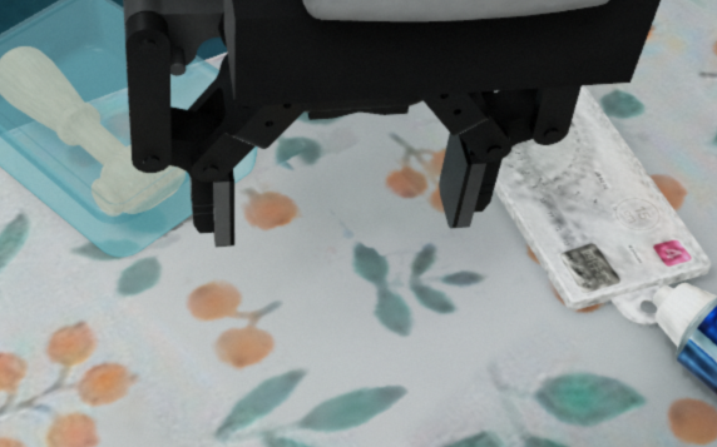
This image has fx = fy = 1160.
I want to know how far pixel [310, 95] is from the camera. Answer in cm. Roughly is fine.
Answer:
approx. 25 centimetres
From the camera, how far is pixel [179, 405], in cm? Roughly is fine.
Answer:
approx. 49 centimetres
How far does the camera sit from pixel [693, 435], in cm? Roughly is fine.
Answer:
approx. 50 centimetres
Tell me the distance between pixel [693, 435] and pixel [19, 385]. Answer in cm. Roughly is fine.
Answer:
approx. 29 centimetres
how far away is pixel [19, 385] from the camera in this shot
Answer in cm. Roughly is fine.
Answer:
approx. 50 centimetres
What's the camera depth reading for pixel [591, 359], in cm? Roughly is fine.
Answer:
approx. 52 centimetres
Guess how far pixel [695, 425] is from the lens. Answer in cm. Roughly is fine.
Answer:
approx. 50 centimetres
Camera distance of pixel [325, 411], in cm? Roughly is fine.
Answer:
approx. 50 centimetres
